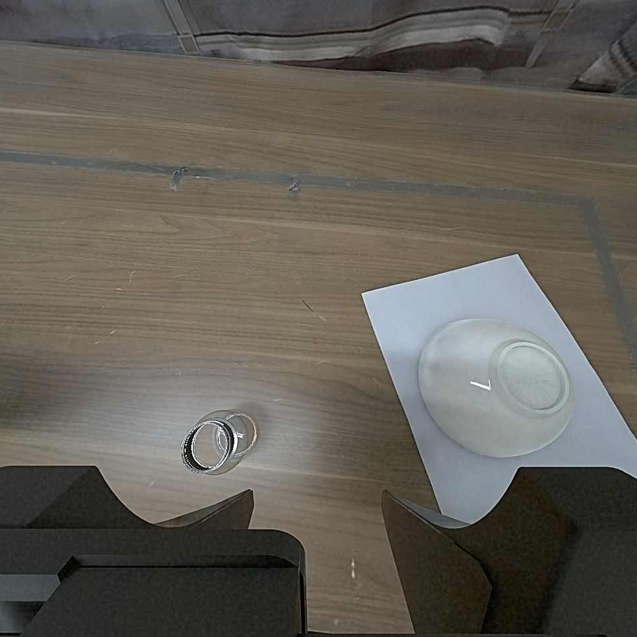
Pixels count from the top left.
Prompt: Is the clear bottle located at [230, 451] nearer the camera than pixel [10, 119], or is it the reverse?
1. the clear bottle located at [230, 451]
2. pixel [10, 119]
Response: 1

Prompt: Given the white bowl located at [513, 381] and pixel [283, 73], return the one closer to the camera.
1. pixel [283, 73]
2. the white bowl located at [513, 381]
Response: 2

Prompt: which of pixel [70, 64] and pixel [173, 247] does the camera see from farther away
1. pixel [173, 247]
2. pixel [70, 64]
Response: 2

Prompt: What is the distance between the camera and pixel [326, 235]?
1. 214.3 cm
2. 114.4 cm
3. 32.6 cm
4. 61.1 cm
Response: 3

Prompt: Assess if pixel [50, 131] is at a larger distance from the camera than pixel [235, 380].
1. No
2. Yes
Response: 2

